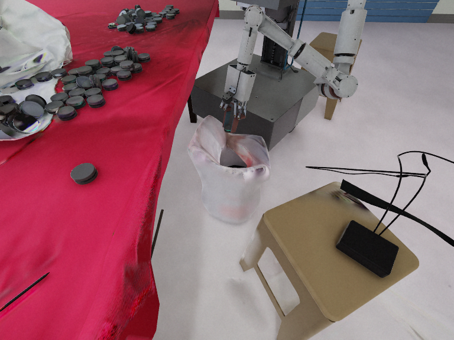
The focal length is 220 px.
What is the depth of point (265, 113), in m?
1.02
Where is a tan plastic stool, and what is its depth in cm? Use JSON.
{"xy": [335, 242], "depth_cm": 54.4}
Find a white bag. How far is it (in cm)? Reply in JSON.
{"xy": [228, 173], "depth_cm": 74.0}
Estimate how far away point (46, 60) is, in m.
0.55
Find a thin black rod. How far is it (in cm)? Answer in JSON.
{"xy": [15, 298], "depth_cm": 22.4}
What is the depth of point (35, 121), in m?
0.39
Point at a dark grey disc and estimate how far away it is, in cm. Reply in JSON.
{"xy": [88, 175], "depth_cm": 31.8}
